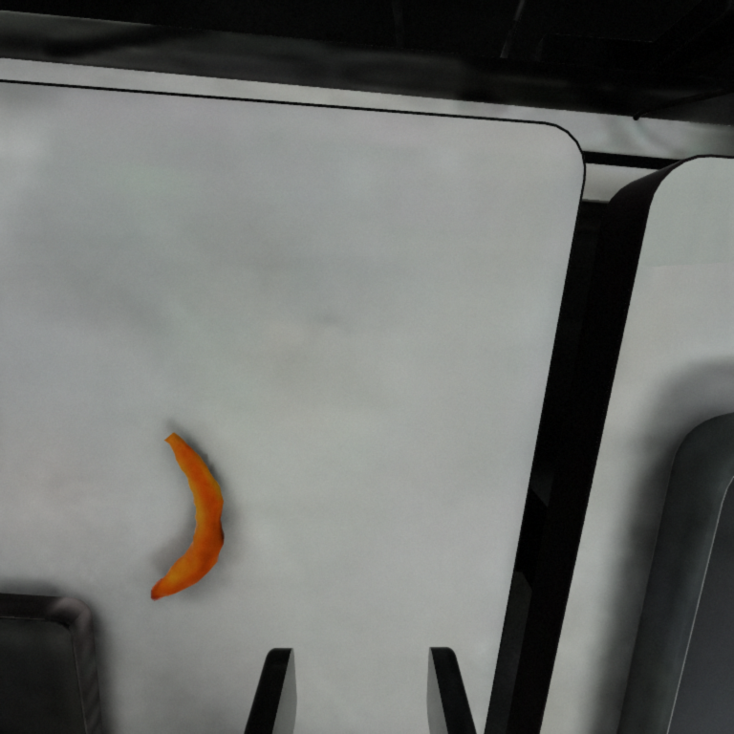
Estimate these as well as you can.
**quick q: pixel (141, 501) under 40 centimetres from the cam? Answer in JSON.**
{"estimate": true}

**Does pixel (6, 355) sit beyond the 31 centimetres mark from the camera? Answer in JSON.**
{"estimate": false}

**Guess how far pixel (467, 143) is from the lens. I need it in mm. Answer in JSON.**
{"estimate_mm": 138}

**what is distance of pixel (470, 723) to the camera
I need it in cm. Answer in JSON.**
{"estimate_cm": 7.6}

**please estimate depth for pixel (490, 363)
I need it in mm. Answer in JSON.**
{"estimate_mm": 155}

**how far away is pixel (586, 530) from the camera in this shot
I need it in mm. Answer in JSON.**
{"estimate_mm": 160}

